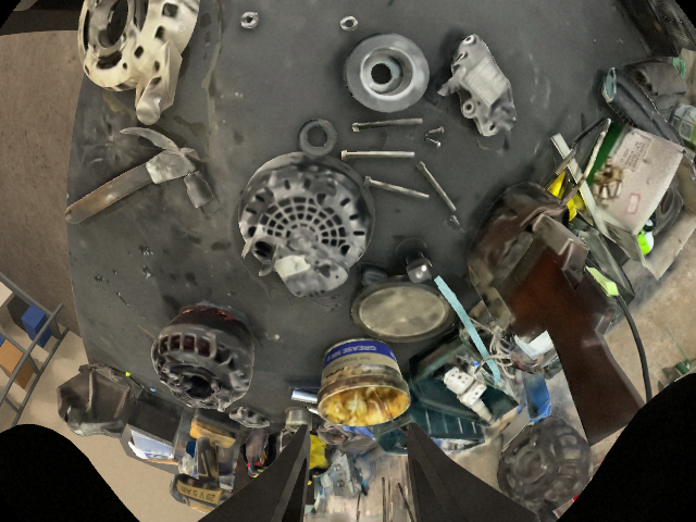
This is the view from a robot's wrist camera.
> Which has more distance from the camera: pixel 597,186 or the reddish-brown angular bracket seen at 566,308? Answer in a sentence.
It would be pixel 597,186.
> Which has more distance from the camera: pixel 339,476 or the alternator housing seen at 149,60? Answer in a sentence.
It would be pixel 339,476.
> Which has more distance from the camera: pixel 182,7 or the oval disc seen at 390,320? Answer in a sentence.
It would be the oval disc seen at 390,320.
